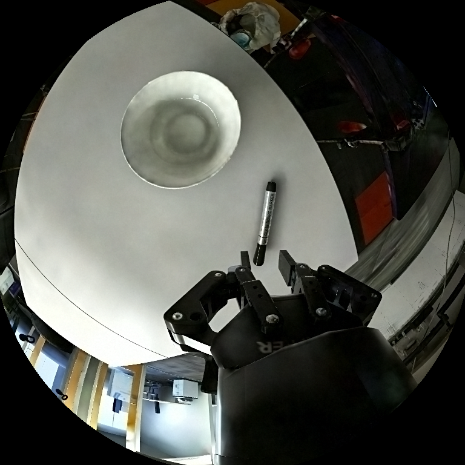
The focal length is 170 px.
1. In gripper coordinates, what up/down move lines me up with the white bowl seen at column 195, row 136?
Up 13.8 cm.
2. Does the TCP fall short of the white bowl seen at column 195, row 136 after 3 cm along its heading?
Yes.
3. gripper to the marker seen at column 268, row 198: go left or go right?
Right.
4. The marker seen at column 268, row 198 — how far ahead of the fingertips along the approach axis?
Around 7.6 cm.
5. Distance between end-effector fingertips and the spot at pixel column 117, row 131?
Around 26.4 cm.
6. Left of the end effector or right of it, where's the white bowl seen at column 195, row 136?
Left.
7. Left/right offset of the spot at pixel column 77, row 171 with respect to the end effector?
Left 29.5 cm.
